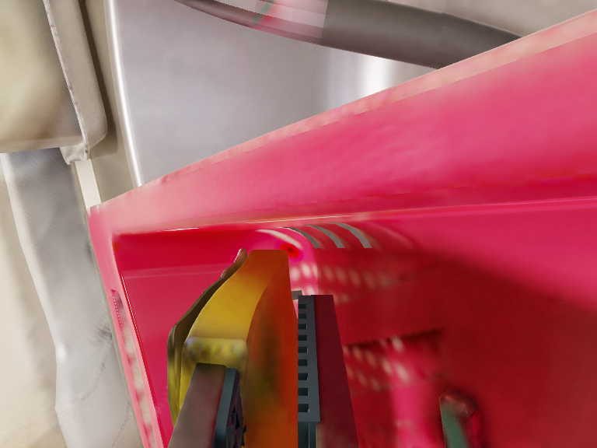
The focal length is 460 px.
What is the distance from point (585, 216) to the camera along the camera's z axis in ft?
0.318

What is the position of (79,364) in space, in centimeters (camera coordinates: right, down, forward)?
(-15.4, 9.9, 32.0)

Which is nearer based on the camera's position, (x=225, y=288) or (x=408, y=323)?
(x=225, y=288)

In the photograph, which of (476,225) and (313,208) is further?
(476,225)

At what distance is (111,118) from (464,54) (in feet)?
0.584

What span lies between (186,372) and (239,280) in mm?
34

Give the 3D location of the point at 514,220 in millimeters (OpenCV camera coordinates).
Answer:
(53, -1, 111)

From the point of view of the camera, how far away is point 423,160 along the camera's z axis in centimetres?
4.9

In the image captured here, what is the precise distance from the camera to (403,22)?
0.137 m

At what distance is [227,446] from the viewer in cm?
8.3

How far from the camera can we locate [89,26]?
0.234 meters

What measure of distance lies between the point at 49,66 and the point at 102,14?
4.2 cm

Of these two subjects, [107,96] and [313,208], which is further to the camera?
[107,96]

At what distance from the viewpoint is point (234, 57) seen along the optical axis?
9.18 inches

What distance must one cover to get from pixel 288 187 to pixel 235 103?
7.21 inches

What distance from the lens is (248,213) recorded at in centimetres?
8.4

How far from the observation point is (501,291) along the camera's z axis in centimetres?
12.9
